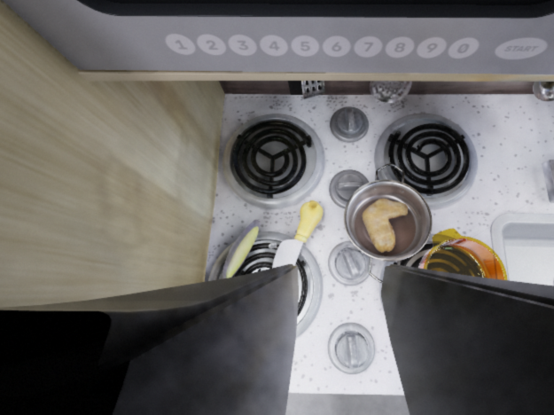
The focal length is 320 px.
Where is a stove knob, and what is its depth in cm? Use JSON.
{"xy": [352, 259], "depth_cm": 36.9}
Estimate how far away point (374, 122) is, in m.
0.442
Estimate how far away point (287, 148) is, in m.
0.420
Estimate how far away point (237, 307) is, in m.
0.030
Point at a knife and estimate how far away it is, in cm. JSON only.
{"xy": [288, 254], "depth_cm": 37.2}
